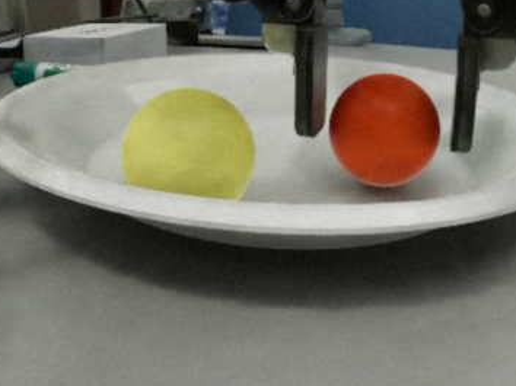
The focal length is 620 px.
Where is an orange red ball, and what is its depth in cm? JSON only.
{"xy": [379, 133], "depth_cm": 19.1}
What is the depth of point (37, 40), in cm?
46.1
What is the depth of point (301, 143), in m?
0.265
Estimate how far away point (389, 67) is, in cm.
31.0
